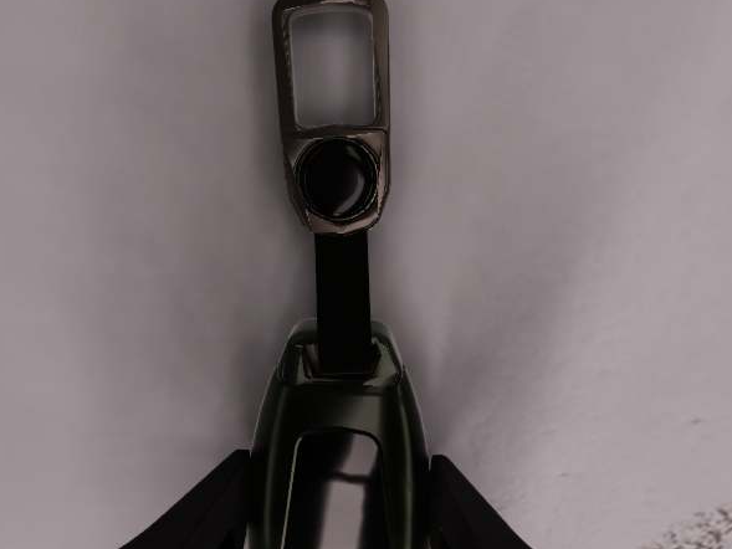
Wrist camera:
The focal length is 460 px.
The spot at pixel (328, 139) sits 8.4 centimeters from the camera.
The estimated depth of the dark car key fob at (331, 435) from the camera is 9.1 centimeters.
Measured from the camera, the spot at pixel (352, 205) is 8.6 centimeters away.
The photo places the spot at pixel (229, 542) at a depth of 8.9 centimeters.
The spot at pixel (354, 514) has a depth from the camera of 9.5 centimeters.
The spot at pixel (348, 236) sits 8.9 centimeters from the camera.
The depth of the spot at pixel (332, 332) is 8.7 centimeters.
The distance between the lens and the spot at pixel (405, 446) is 9.3 centimeters.
